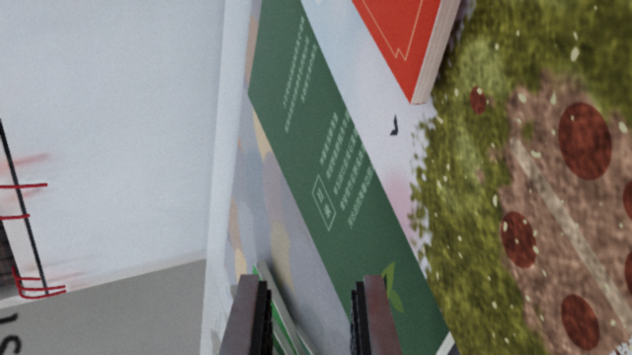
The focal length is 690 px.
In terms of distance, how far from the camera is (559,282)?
7.02 inches

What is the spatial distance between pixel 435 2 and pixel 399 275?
12.6 centimetres

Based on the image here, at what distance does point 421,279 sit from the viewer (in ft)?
0.867

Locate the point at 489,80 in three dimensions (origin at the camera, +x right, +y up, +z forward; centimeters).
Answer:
(4.8, 2.7, 19.2)

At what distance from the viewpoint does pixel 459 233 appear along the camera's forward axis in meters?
0.222

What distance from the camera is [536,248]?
0.607 feet

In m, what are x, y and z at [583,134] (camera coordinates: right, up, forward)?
(0.061, 0.010, 0.159)

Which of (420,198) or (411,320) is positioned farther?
(411,320)

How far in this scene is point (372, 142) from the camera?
271 mm

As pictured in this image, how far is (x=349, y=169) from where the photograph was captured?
0.312 m

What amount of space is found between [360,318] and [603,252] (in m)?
0.059

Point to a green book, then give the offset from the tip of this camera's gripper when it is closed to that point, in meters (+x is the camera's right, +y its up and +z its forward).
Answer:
(304,339), offset (-0.006, -0.070, 0.276)

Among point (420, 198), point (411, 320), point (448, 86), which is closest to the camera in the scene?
point (448, 86)

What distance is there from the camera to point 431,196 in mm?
235

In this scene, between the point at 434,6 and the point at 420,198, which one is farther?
the point at 420,198

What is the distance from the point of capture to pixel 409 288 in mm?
275

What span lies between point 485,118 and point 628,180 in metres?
0.055

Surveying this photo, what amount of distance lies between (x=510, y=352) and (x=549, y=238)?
0.151 feet
